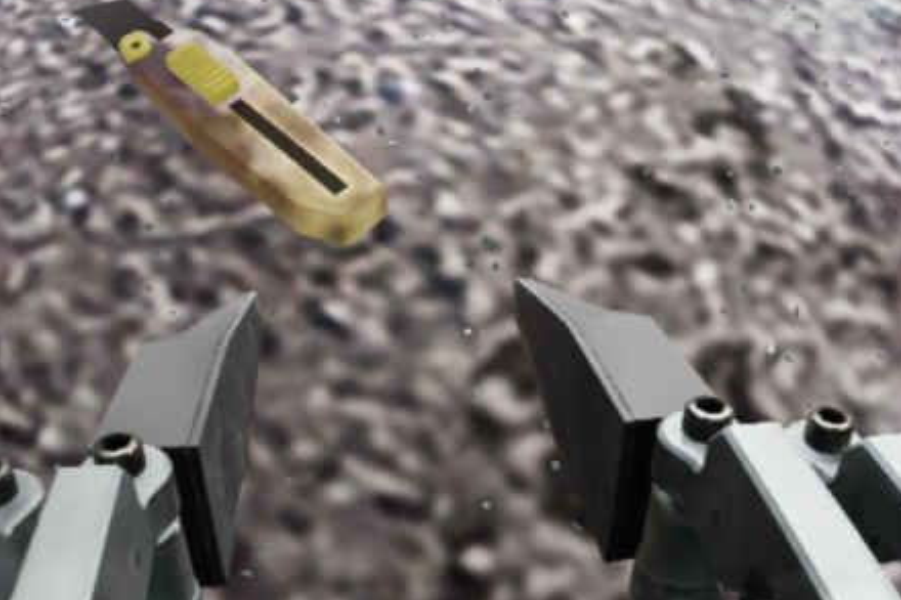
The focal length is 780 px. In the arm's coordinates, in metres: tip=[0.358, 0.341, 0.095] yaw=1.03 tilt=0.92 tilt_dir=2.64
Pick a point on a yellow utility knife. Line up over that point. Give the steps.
Yellow utility knife: at (336, 183)
Going straight down, the gripper lands at: (397, 394)
Offset right in the image ≈ -0.011 m
Offset up in the image ≈ 0.051 m
Image right, in the arm's axes = (cos(yaw), sin(yaw)) = (cos(1.03), sin(1.03)) = (0.515, 0.857)
Image up, in the arm's axes = (-sin(yaw), cos(yaw)) = (-0.857, 0.515)
Move = offset right × image right + offset up × image up = -0.011 × (0.515, 0.857) + 0.051 × (-0.857, 0.515) = (-0.049, 0.017) m
Goal = tip + move = (0.358, 0.341) + (-0.049, 0.017) = (0.309, 0.358) m
Distance to move = √((-0.049)² + 0.017²) = 0.052 m
Lined up already (within 0.02 m)? 0.052 ≥ 0.02, so no
